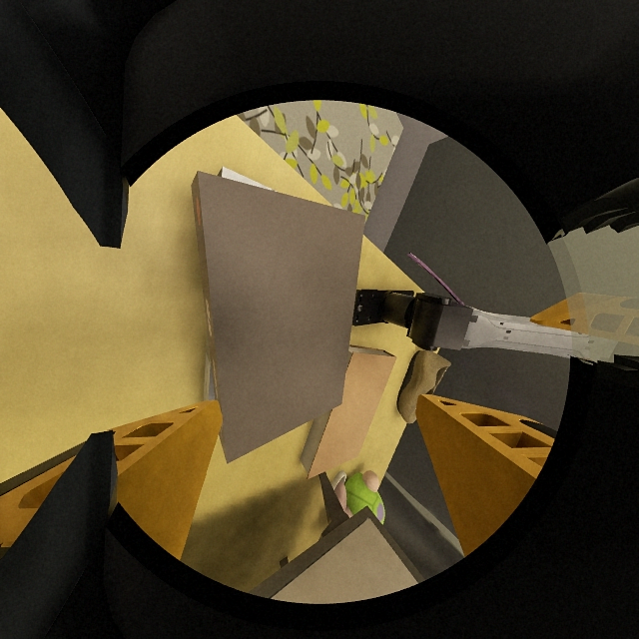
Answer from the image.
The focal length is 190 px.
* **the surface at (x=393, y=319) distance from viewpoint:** 374 millimeters
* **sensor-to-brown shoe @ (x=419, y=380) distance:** 555 millimeters
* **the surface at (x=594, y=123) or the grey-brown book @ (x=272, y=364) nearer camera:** the surface at (x=594, y=123)
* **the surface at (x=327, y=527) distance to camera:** 350 millimeters
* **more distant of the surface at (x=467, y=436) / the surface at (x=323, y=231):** the surface at (x=323, y=231)
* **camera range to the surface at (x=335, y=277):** 223 millimeters
